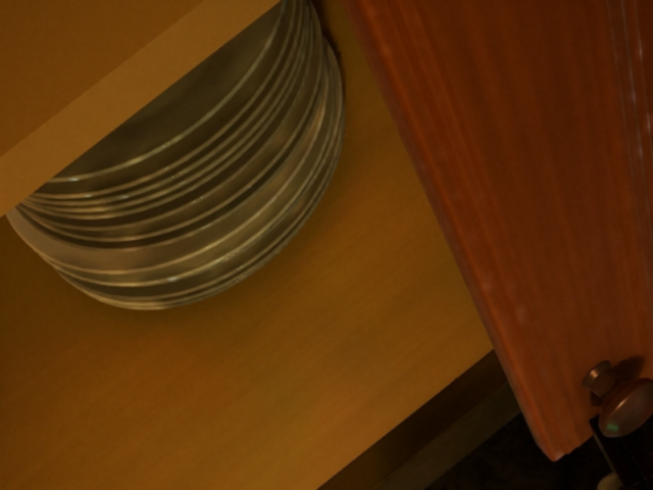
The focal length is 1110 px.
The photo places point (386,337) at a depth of 55.3 cm.
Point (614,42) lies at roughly 31.0 cm from the camera.
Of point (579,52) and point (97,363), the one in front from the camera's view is point (579,52).
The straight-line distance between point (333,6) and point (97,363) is 25.7 cm.
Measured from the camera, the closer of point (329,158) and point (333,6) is point (329,158).
